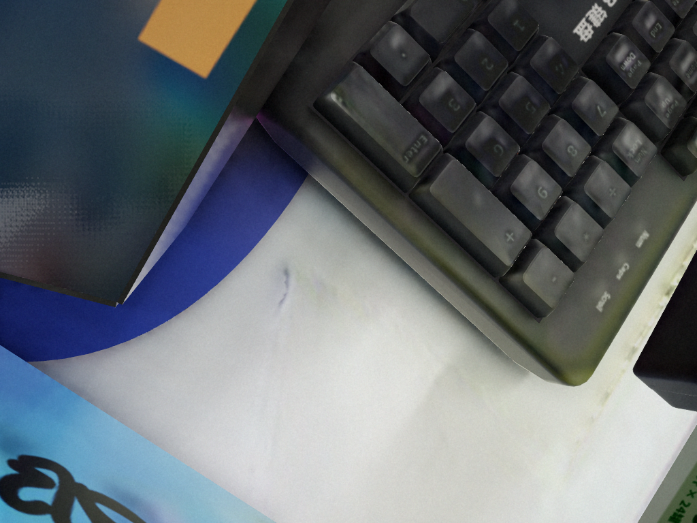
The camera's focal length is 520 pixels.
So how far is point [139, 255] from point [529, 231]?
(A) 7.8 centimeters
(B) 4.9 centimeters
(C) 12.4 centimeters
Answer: C
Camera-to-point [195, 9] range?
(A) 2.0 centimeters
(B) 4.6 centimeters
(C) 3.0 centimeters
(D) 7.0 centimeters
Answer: D
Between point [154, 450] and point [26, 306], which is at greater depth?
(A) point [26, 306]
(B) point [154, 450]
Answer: A
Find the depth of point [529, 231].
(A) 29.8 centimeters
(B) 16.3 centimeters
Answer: B
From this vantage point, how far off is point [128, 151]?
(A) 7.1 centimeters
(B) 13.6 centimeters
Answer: A
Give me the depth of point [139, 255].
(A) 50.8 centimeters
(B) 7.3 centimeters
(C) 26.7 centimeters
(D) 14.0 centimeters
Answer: B
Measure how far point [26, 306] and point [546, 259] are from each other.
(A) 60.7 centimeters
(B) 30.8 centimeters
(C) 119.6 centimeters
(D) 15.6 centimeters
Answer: D
